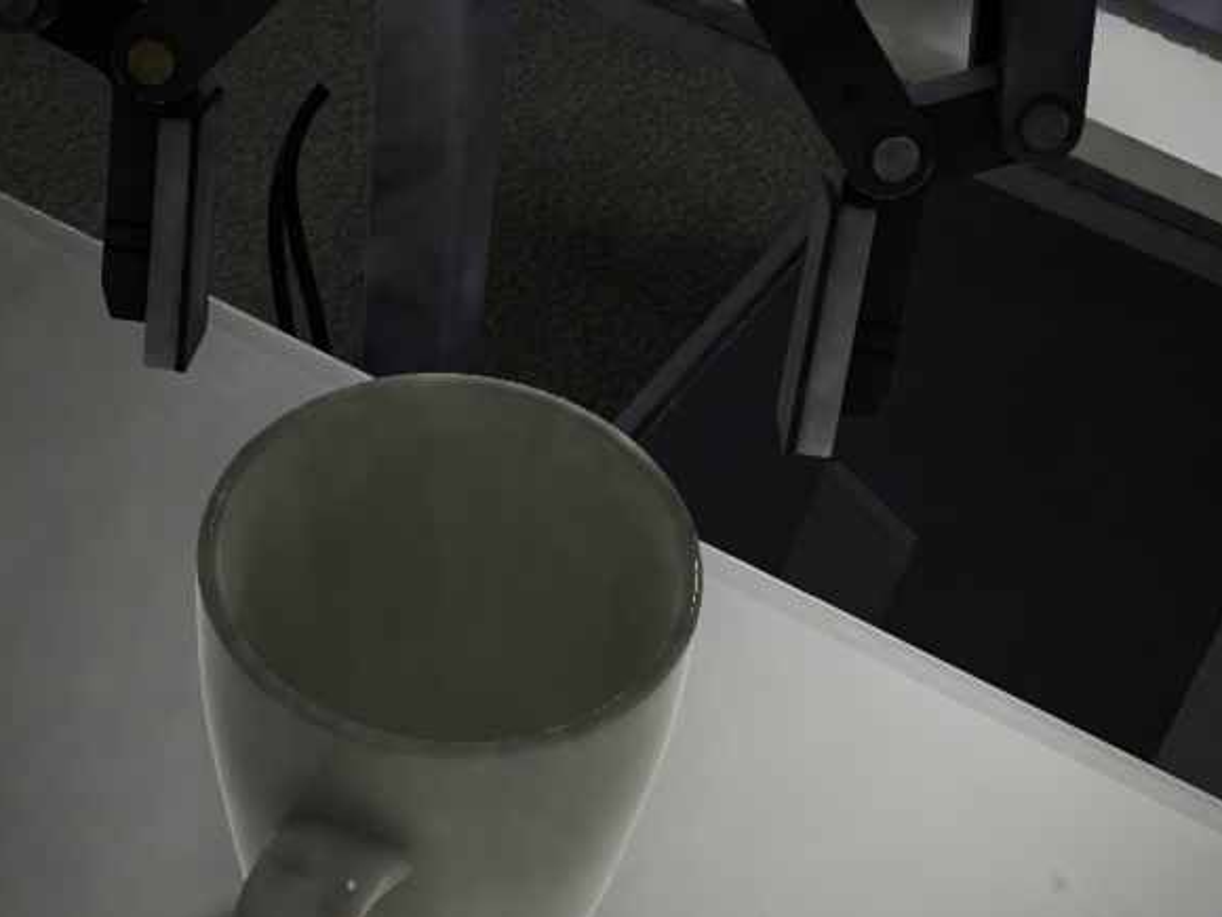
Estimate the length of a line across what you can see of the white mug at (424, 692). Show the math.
True size: about 6.6 cm
Edges: (202, 692), (682, 692)
Size in pixels = 682 - 202 = 480 px
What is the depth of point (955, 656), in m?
1.324
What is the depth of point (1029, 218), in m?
1.592
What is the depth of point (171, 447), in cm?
46.4
